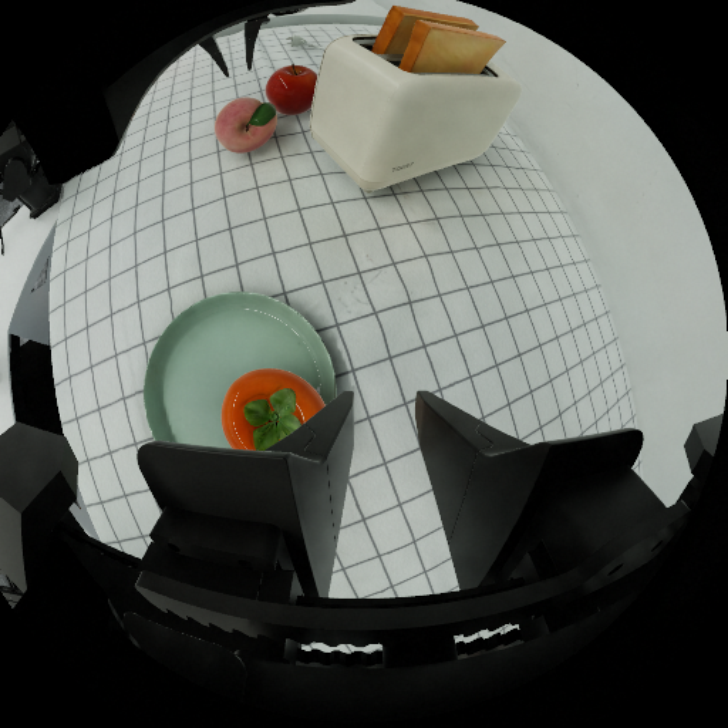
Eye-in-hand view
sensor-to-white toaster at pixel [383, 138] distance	21.0 cm
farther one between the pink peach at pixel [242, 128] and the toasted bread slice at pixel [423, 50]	The pink peach
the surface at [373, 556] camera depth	25.5 cm
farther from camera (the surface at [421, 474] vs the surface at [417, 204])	The surface at [417, 204]
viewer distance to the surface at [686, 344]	25.6 cm
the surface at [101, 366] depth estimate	22.8 cm
